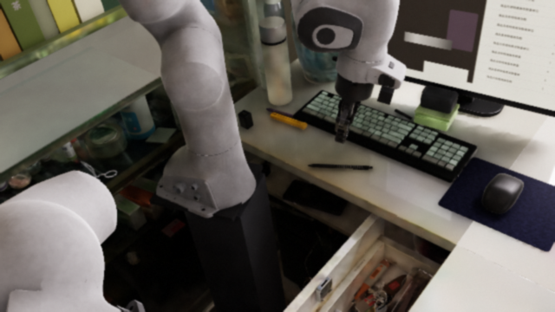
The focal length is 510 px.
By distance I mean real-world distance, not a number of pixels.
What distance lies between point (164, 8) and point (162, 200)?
0.459 m

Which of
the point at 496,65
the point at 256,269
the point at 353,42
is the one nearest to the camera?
the point at 353,42

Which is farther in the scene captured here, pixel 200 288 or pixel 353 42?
pixel 200 288

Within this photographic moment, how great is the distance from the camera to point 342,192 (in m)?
1.103

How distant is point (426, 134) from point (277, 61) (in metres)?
0.400

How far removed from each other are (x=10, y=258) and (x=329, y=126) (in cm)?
97.2

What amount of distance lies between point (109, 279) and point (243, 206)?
0.697 metres

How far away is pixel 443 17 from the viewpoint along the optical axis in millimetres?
1123

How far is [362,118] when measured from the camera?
1250mm

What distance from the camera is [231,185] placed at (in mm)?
1058

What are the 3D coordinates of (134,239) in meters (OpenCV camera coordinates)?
(-0.402, 0.236, 1.434)

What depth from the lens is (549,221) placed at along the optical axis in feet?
3.186

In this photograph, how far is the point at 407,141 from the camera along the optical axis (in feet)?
3.849

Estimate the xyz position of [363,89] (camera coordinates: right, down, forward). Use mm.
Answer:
(165, -127, 971)

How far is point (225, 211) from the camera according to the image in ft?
3.506

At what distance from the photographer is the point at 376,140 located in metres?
1.187

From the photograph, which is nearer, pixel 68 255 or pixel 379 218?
pixel 68 255

